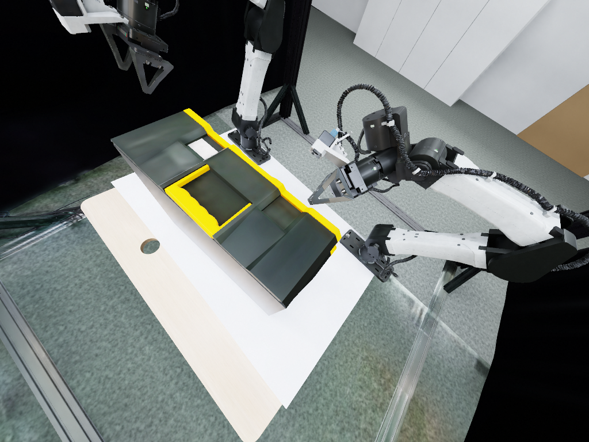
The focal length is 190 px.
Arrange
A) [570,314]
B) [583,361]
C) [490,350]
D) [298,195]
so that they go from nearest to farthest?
[298,195]
[583,361]
[570,314]
[490,350]

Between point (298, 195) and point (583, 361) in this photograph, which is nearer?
point (298, 195)

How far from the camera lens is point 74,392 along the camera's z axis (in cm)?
77.3

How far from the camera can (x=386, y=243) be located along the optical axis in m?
0.52

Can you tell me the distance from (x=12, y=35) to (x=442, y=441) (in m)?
2.52

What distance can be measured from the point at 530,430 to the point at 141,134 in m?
1.72

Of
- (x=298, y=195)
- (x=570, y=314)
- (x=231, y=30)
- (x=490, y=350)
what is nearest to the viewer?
(x=298, y=195)

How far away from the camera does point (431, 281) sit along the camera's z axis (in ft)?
4.36

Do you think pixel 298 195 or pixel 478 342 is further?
pixel 478 342

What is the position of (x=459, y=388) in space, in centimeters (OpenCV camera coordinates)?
(90.8, 91.8, 105.4)

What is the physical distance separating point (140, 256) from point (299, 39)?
162.8 cm

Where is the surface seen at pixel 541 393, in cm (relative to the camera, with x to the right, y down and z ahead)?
(113.5, 79.2, 88.2)

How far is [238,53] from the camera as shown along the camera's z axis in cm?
147.1

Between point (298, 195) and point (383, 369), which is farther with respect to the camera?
point (383, 369)

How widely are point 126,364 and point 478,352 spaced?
1.89 meters

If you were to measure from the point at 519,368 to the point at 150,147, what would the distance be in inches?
72.85

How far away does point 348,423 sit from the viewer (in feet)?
2.93

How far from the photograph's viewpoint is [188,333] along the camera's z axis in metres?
0.49

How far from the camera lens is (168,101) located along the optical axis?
1.30 m

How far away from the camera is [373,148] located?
37.6cm

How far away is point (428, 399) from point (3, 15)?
243.1 centimetres

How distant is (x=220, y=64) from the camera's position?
1.41 meters

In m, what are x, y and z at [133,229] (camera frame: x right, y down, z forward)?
(-0.486, 0.025, 0.578)
